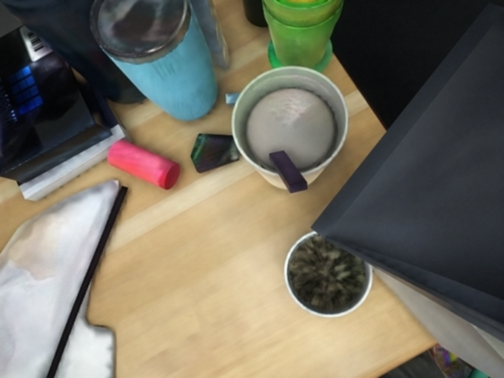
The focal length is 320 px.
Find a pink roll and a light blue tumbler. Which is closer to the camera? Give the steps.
Pink roll: pixel (148, 163), depth ≈ 37.3 cm
Light blue tumbler: pixel (193, 81), depth ≈ 32.5 cm
Compare the depths: 32.5 < 37.3
Closer to the camera: light blue tumbler
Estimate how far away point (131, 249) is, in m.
0.391
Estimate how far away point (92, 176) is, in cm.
41.5
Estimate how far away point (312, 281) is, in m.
0.311
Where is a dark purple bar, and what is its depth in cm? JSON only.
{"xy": [287, 174], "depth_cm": 24.9}
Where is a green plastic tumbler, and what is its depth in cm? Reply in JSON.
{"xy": [300, 18], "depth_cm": 30.1}
